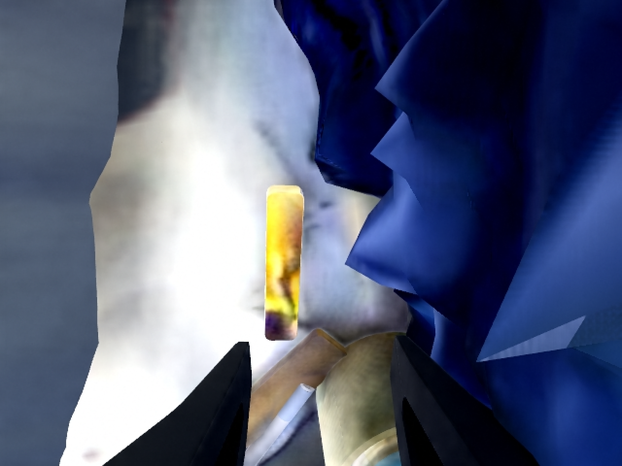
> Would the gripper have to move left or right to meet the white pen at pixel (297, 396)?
Left
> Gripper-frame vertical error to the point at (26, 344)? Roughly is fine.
Down by 1 cm
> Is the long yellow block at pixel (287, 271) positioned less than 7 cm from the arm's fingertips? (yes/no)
No
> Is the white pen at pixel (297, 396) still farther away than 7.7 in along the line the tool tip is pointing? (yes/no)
No
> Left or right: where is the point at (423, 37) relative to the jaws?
Right
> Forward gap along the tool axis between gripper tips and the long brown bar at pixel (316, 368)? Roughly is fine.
11 cm
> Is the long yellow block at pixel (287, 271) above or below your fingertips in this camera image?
Above
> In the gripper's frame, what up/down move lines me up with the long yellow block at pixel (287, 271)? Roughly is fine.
Down by 4 cm
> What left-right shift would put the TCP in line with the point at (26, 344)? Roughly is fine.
Left by 9 cm
